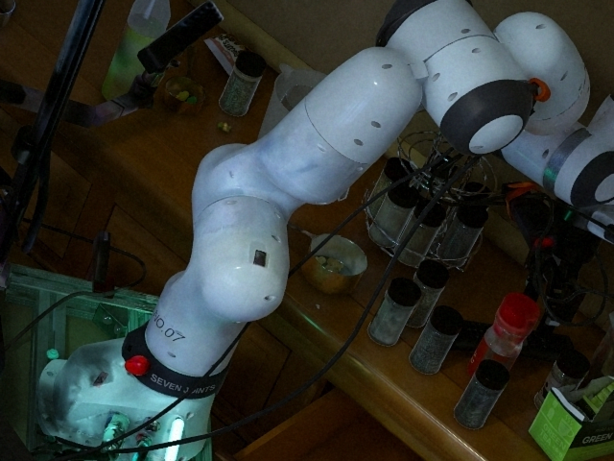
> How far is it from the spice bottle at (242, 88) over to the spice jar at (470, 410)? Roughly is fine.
about 0.6 metres
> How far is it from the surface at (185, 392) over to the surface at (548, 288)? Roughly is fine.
about 0.6 metres
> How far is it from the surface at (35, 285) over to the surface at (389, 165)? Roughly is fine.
about 0.5 metres
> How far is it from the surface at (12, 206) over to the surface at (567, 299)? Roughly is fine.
about 0.7 metres
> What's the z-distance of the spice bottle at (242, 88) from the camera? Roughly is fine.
about 3.4 metres
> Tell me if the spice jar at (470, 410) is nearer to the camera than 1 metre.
no
